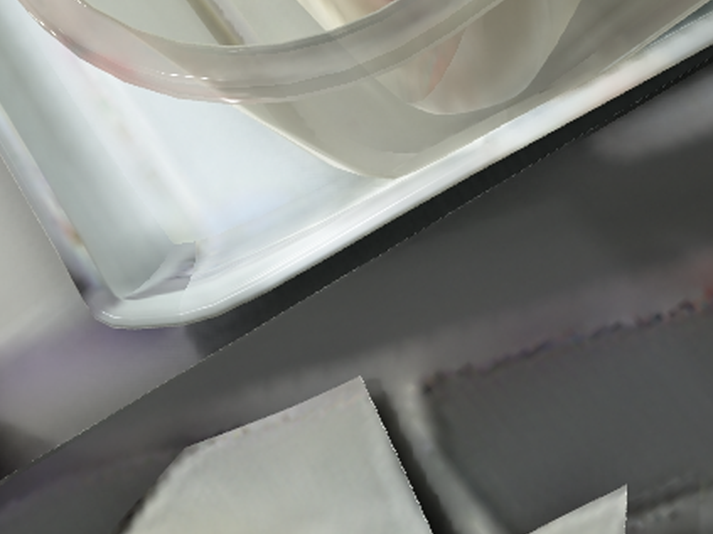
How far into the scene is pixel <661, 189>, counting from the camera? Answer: Somewhere near 0.270m.
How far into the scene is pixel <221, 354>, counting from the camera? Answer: Somewhere near 0.276m.
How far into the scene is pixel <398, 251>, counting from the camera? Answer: Somewhere near 0.275m.
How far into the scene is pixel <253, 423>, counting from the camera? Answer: Somewhere near 0.269m.
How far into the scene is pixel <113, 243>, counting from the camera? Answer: Somewhere near 0.296m.
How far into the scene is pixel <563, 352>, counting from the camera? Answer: Somewhere near 0.266m.
